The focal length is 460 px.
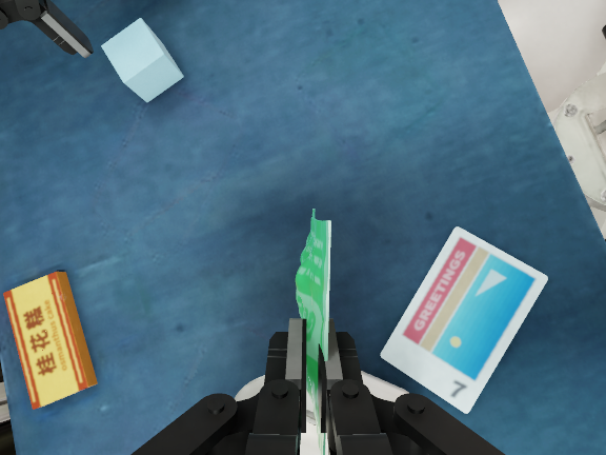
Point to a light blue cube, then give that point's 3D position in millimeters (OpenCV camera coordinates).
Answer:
(138, 53), at (-163, -172, 454)

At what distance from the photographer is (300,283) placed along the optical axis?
0.18 metres

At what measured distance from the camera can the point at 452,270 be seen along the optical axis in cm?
42.6

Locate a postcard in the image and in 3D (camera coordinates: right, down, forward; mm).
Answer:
(475, 305), at (157, 71, 419)

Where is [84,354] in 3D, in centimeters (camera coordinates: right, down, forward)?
(-22.0, 12.8, 46.2)

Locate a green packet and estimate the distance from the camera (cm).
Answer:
[317,242], 17.1 cm

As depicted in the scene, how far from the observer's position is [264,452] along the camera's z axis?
111mm

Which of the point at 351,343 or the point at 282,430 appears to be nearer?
the point at 282,430

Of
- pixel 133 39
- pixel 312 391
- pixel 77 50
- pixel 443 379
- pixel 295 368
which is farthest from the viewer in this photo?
pixel 133 39

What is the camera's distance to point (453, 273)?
1.397 feet

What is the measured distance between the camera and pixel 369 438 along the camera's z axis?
115mm

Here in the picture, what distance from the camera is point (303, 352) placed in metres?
0.16

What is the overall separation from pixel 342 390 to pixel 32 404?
1.454ft

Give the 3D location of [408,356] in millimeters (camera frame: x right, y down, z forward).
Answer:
(97, 118, 422)

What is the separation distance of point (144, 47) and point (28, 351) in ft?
1.07

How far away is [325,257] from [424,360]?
1.001ft

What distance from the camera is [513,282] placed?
417 mm

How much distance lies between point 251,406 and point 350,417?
0.03 m

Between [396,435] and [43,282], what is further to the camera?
[43,282]

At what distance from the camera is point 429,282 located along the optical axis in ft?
1.40
